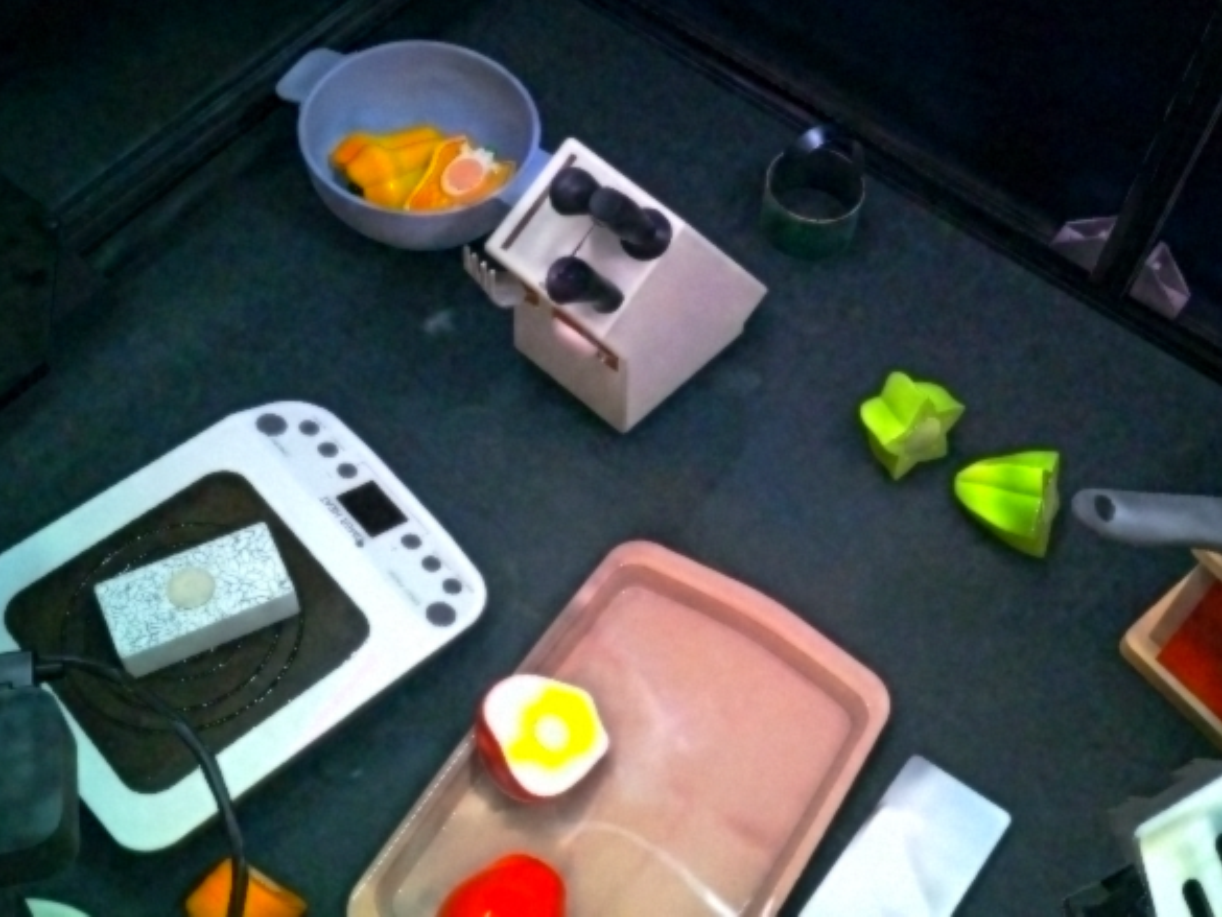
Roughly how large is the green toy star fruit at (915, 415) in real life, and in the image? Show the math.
Actual span: about 4.7 cm
Endpoints: (877, 458), (941, 388)
Span in pixels = sqrt((941 - 877)^2 + (458 - 388)^2) = 95 px
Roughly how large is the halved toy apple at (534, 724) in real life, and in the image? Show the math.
Actual span: about 5.3 cm
Endpoints: (514, 677), (563, 793)
Span in pixels = sqrt((563 - 514)^2 + (793 - 677)^2) = 126 px
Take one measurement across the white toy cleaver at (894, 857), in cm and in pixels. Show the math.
Actual span: about 5.2 cm
Endpoints: (856, 831), (958, 903)
Span in pixels = sqrt((958 - 856)^2 + (903 - 831)^2) = 125 px
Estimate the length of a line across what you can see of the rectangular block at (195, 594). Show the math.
Actual span: about 4.1 cm
Endpoints: (179, 553), (215, 645)
Span in pixels = sqrt((215 - 179)^2 + (645 - 553)^2) = 99 px
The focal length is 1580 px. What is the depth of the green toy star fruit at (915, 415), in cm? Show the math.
Distance = focal length * actual span / span in pixels = 1580 * 4.7 / 95 = 78.2 cm
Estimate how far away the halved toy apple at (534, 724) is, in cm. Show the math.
Distance = focal length * actual span / span in pixels = 1580 * 5.3 / 126 = 66.5 cm
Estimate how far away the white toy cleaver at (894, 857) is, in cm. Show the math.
Distance = focal length * actual span / span in pixels = 1580 * 5.2 / 125 = 65.7 cm
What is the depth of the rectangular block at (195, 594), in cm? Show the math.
Distance = focal length * actual span / span in pixels = 1580 * 4.1 / 99 = 65.4 cm
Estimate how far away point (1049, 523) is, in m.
0.770
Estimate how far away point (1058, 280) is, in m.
0.865
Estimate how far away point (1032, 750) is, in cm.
71.7
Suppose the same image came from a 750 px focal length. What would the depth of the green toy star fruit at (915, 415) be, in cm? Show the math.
Distance = focal length * actual span / span in pixels = 750 * 4.7 / 95 = 37.1 cm
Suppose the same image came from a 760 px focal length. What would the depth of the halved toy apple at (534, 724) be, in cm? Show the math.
Distance = focal length * actual span / span in pixels = 760 * 5.3 / 126 = 32.0 cm
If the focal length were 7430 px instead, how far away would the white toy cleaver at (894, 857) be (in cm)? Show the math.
Distance = focal length * actual span / span in pixels = 7430 * 5.2 / 125 = 309.1 cm
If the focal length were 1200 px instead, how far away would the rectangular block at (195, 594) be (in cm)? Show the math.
Distance = focal length * actual span / span in pixels = 1200 * 4.1 / 99 = 49.7 cm
